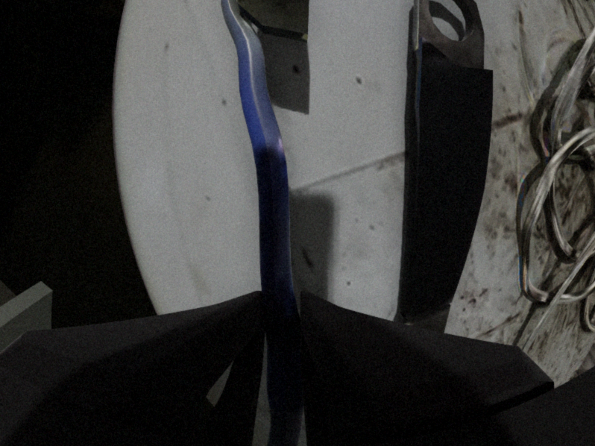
relative depth the black handled adjustable wrench @ [445, 186] wrt the blue toothbrush @ [268, 1]: 35 millimetres
the spot at pixel [15, 288] distance to camera: 984 millimetres
the white power cord @ [583, 57] depth from viewpoint: 64 millimetres
camera-to-spot at pixel [294, 18] distance: 66 millimetres
